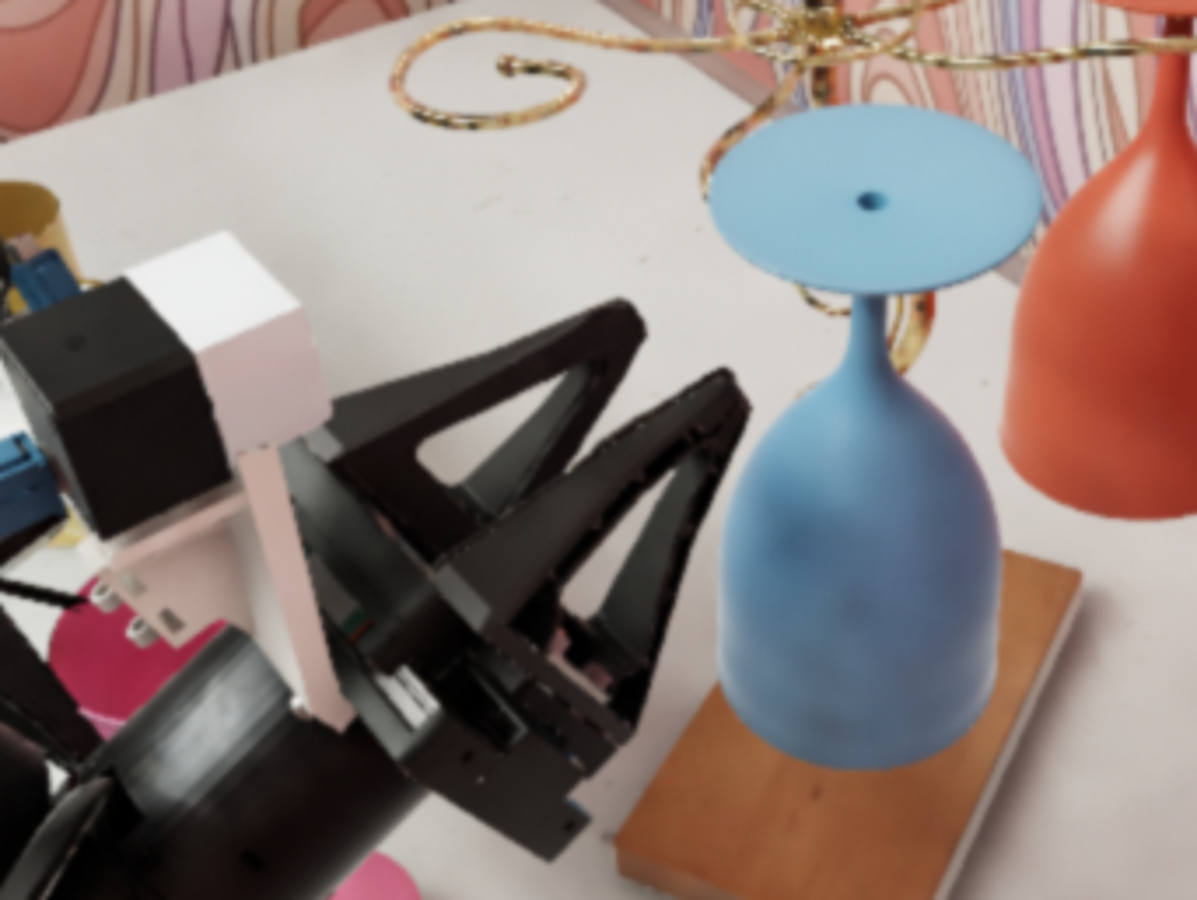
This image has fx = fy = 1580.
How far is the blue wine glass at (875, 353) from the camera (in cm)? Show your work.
Actual size ≈ 18.0 cm
Opposite edges: (875, 105), (875, 770)
Size in the image = 770 − 105 = 665 px
Depth = focal length × actual size ÷ size in the image = 1580 × 18.0 ÷ 665 = 42.8 cm
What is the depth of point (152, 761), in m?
0.32
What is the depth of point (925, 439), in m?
0.40
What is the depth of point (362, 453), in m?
0.34
